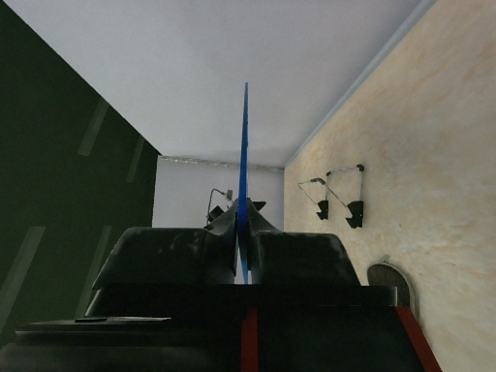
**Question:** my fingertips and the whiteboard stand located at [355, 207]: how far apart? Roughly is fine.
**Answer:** about 0.37m

